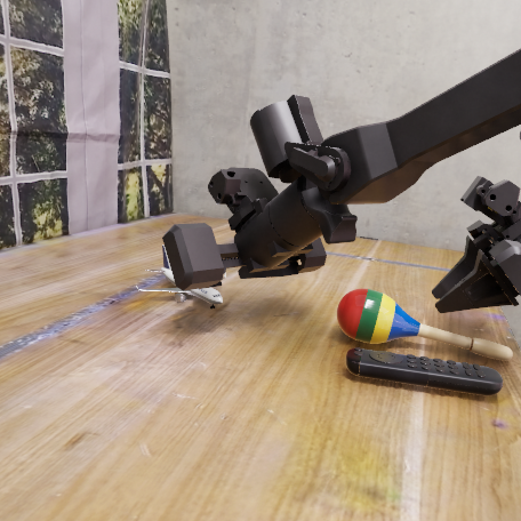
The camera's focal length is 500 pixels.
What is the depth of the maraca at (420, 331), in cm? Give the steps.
True size ≈ 19.1 cm
Edges: (337, 307), (511, 357)
Apparent size = √((511 − 337)² + (357 − 307)²) = 181 px
Distance from the camera = focal length × true size / apparent size = 500 × 19.1 / 181 = 52.8 cm
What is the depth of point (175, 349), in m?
0.48
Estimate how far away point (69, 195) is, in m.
0.89
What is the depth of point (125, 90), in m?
1.01
